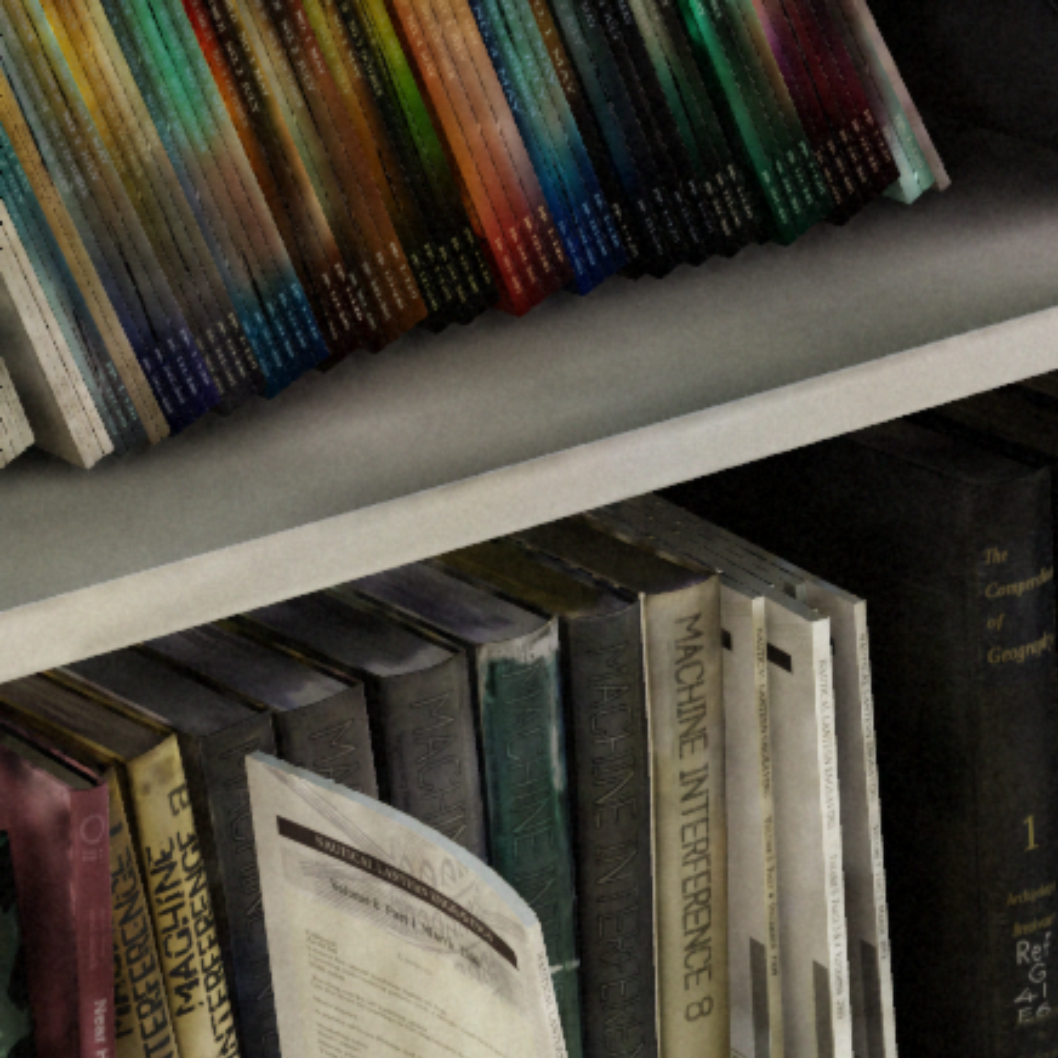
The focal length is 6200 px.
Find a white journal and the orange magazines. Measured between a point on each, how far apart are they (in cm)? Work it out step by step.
White journal: pixel (753, 913), depth ≈ 251.2 cm
Orange magazines: pixel (498, 207), depth ≈ 232.6 cm
Difference in the image plane ≈ 28.9 cm
Depth difference = 251.2 - 232.6 = 18.6 cm
Total distance = √(difference in the image plane² + depth difference²) = √(28.9² + 18.6²) = 34.4 cm
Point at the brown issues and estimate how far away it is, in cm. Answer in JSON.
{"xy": [348, 74], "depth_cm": 226.8}
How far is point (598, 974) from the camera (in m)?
2.47
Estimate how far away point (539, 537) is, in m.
2.51
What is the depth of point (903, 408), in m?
2.32
